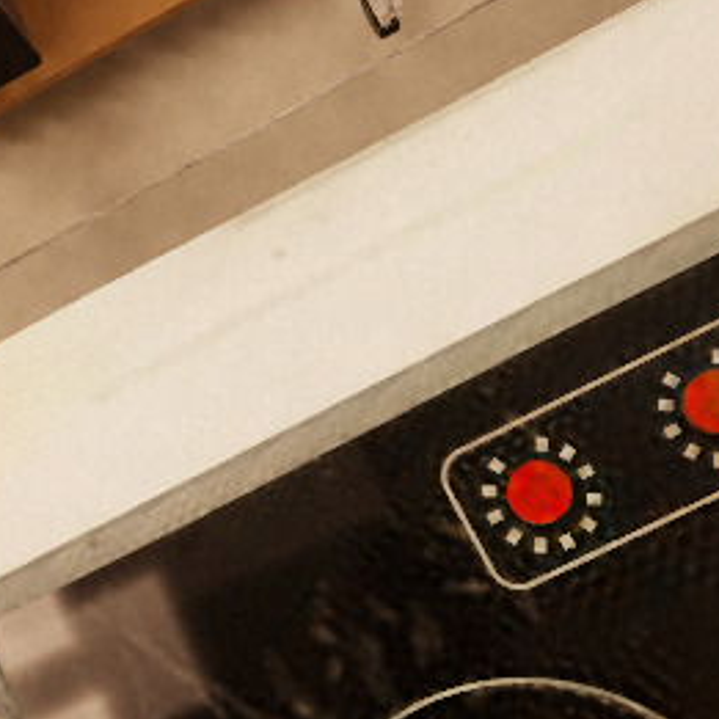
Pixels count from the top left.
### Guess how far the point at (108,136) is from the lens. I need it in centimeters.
Close to 99.1cm.

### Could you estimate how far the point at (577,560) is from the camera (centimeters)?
About 22.6cm.

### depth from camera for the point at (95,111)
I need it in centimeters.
99.6cm or so.

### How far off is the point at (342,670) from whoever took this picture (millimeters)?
That's 226mm.

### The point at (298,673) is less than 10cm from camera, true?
no

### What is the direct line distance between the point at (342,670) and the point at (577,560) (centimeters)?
~4.9cm

